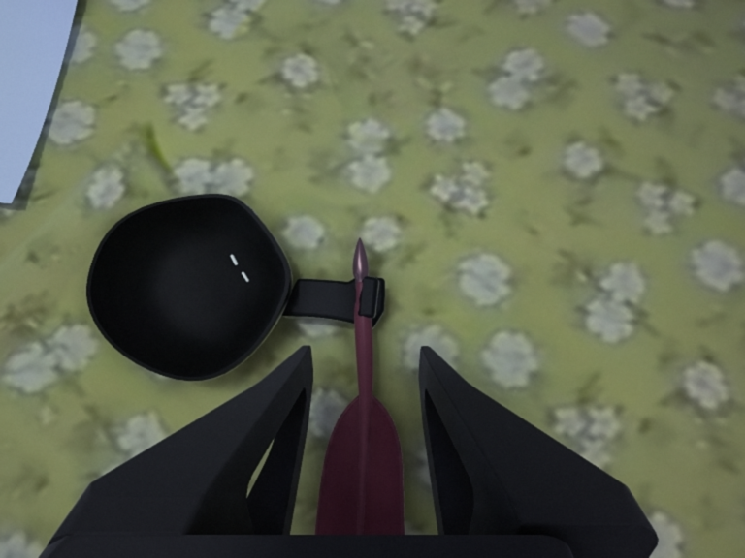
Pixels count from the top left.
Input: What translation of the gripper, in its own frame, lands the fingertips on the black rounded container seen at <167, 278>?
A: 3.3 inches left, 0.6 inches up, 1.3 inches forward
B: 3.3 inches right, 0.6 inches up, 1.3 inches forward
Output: A: 3.3 inches left, 0.6 inches up, 1.3 inches forward
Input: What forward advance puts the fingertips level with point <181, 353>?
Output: 0.4 inches
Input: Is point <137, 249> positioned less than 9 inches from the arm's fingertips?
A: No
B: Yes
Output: B: Yes
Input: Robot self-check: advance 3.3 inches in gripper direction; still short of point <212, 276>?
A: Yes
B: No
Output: B: No
